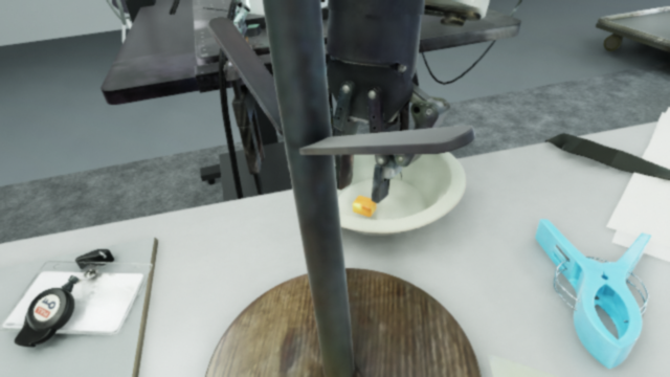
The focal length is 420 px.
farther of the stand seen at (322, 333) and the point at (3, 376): the point at (3, 376)
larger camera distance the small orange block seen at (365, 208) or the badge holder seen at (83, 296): the small orange block
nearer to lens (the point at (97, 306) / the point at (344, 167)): the point at (97, 306)
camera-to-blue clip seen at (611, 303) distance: 0.303 m
